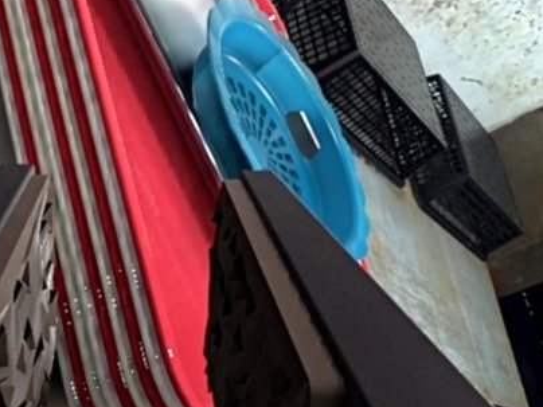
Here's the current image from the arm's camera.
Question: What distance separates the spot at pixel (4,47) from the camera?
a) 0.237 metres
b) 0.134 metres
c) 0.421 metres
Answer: c

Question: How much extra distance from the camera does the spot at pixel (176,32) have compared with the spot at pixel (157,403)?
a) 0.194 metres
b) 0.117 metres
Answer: a

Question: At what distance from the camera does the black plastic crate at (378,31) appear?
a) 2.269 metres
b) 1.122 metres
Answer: b

